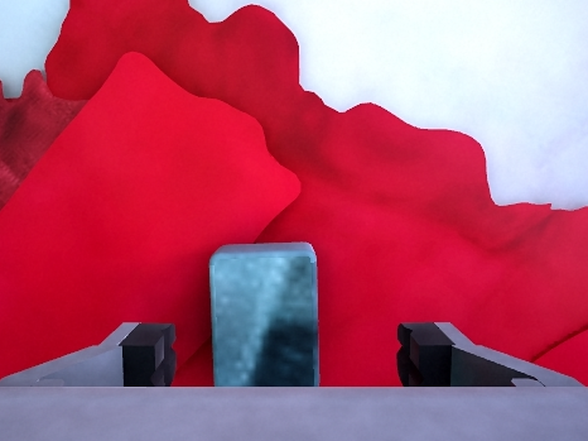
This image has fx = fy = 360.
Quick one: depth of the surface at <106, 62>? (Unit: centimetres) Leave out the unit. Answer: 16.8
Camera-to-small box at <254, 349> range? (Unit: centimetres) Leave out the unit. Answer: 15.5
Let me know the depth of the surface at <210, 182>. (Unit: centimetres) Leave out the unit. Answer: 17.0
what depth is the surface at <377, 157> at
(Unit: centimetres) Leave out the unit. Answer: 17.6
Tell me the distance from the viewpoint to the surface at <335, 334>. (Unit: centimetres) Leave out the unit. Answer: 18.6
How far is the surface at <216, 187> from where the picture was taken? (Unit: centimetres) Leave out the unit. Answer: 17.0
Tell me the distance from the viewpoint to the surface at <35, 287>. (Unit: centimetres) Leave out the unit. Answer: 17.4
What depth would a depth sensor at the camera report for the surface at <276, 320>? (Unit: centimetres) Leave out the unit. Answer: 15.4
